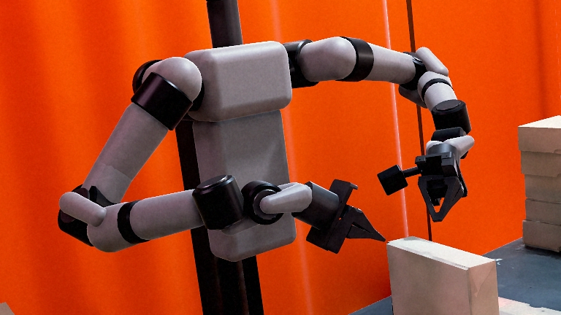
Q1. Work out how far the cardboard box near [551, 189] is from the camera's viewpoint.
A1. 1.47 m

Q2. Depth to the spot at [160, 209], please.
A2. 1.02 m

Q3. For my depth test, please say which of the spot at [461, 273] and the spot at [286, 82] is the farther object.
A3. The spot at [286, 82]

